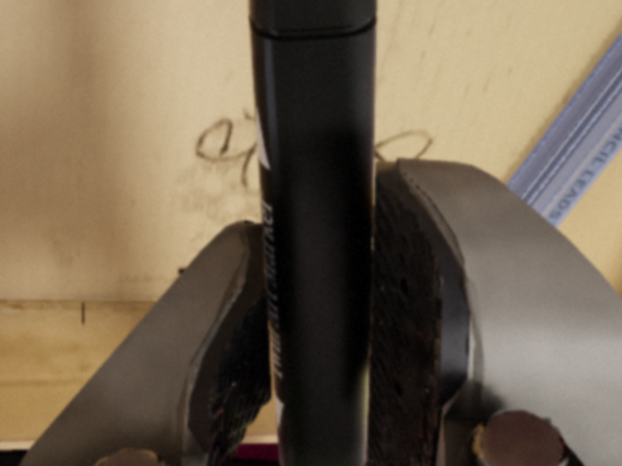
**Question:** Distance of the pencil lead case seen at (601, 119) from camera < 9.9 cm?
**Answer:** No

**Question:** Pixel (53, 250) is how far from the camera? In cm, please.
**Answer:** 20.5 cm

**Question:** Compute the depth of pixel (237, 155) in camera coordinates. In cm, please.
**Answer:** 19.8 cm

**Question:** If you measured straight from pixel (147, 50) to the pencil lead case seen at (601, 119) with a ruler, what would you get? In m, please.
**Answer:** 0.098 m

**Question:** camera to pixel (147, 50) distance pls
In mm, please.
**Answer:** 179 mm

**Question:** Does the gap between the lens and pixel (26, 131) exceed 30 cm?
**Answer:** No

